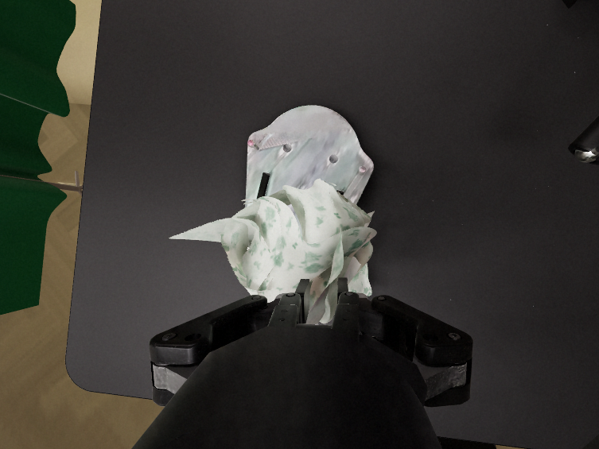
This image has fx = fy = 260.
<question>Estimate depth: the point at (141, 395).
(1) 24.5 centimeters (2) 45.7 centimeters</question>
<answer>(2)</answer>
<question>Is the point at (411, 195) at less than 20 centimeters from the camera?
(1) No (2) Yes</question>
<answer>(1)</answer>
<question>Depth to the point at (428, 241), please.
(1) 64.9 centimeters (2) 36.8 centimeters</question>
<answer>(2)</answer>
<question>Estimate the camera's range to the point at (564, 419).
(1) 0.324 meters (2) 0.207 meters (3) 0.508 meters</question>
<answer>(1)</answer>
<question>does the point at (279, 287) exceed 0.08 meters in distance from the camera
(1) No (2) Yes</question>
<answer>(2)</answer>
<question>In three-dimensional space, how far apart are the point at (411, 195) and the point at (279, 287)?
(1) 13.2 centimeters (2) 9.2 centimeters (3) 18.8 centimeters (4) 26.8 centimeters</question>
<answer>(4)</answer>
